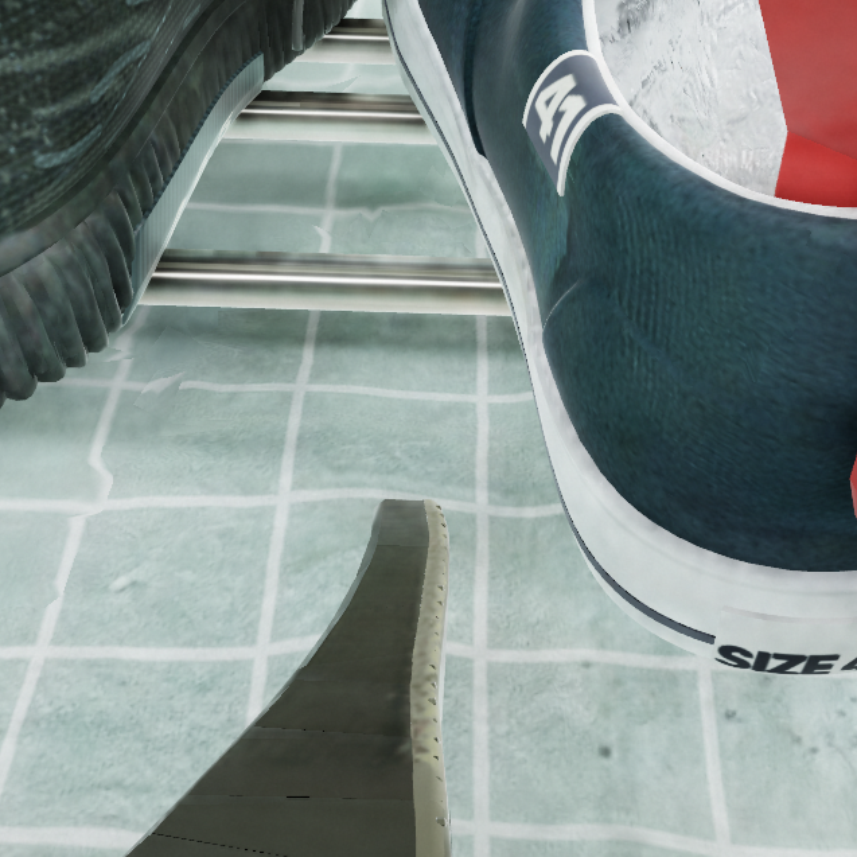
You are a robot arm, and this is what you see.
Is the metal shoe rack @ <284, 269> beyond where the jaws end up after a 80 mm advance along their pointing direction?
yes
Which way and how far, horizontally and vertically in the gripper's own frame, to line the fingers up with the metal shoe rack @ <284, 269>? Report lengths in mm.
left: 66 mm / down: 13 mm
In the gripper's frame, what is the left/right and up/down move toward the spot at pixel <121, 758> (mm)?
left: 101 mm / down: 100 mm
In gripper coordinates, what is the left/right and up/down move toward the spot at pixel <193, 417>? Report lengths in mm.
left: 97 mm / down: 71 mm
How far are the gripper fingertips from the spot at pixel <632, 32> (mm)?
136 mm
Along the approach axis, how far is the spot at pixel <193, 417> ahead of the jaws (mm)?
163 mm
